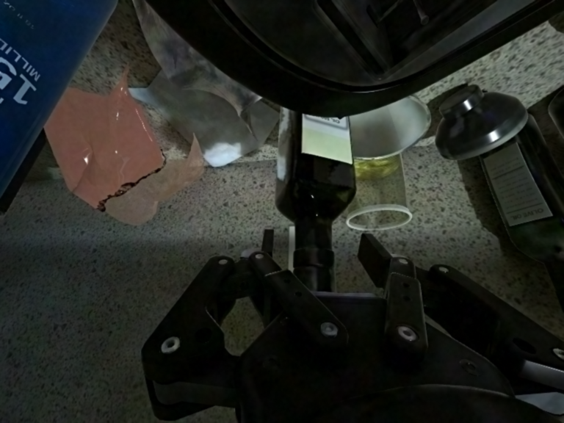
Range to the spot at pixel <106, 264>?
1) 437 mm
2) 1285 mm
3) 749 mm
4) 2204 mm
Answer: 1
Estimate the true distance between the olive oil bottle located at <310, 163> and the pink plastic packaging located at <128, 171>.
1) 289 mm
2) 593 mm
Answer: 1
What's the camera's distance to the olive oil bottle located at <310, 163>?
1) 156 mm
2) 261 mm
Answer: 1
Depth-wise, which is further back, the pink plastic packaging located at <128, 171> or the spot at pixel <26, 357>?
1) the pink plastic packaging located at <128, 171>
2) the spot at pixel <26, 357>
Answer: 2
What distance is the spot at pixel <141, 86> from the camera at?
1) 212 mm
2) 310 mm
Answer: 2
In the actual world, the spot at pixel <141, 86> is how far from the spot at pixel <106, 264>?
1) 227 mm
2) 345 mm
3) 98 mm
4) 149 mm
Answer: 2
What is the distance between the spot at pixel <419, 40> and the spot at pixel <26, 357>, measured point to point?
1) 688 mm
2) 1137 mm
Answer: 1
